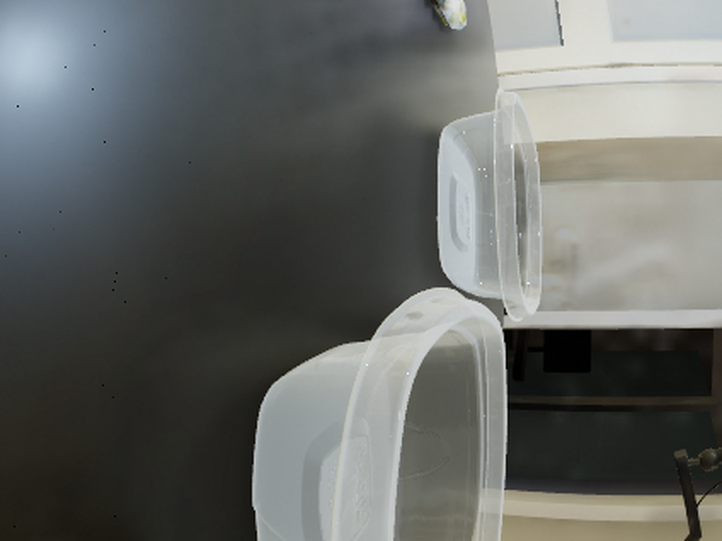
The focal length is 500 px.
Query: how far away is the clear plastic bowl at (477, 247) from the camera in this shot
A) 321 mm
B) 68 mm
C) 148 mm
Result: A)
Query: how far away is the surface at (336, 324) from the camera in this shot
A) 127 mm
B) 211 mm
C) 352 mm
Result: B)
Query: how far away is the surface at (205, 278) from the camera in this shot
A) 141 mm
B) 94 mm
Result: A)
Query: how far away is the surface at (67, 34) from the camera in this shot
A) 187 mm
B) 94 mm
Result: B)
